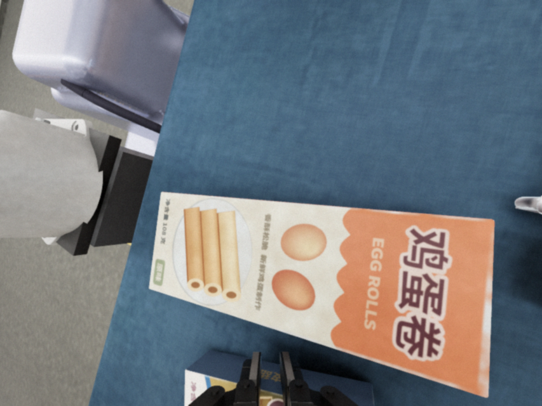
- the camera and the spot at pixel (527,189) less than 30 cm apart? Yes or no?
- Yes.
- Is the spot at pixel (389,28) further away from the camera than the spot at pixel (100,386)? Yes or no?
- No.
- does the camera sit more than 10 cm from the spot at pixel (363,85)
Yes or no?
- Yes.
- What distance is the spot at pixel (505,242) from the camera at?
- 15.0 cm.
